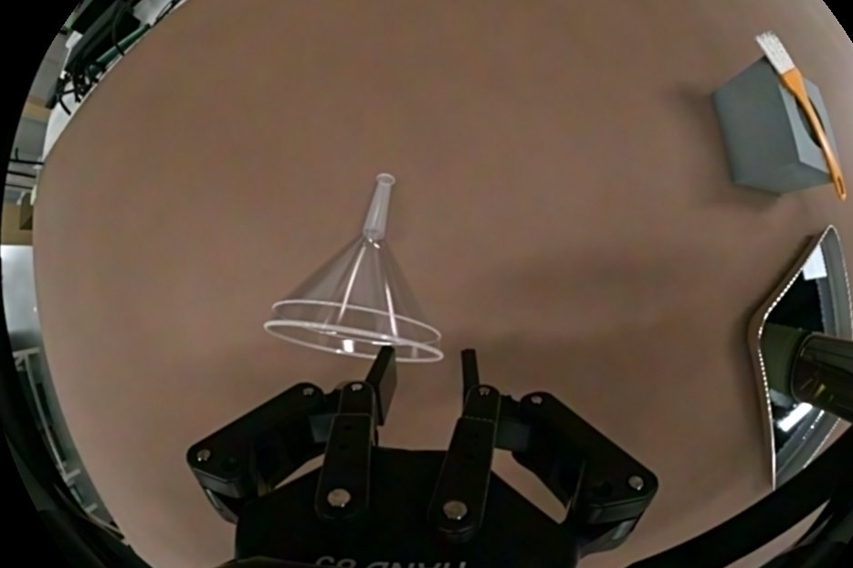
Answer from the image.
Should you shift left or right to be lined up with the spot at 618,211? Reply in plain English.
To reach the spot at 618,211, the hand has to go right.
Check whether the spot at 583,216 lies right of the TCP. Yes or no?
Yes.
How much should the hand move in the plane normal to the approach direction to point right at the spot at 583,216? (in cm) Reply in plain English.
Aligning the claw with the spot at 583,216 in the gripper's frame takes 10.1 cm right and 7.4 cm up.
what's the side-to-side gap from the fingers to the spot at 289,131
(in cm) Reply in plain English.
The off-center distance of the spot at 289,131 from the gripper centerline is 11.6 cm left.
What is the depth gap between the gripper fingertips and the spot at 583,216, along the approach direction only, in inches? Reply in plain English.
The axial distance from the jaws to the spot at 583,216 is 2.7 in.
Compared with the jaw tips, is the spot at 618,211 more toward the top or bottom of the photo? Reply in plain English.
The spot at 618,211 is closer to the top edge than the jaw tips.
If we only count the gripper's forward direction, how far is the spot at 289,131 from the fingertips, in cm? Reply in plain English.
The forward distance from the fingertips along the approach axis to the spot at 289,131 is 8.8 cm.
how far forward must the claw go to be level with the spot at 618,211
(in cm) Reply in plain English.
Along the gripper's pointing direction, the spot at 618,211 lies ahead of the fingertips by 6.8 cm.
